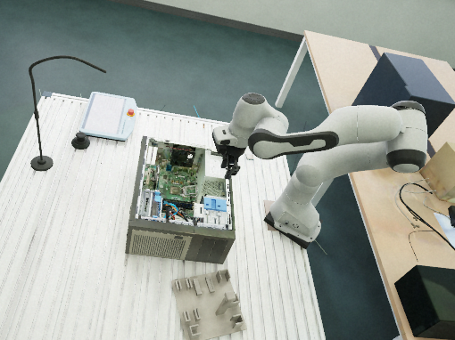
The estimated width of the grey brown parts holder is 0.20 metres.
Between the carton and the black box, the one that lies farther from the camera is the carton.
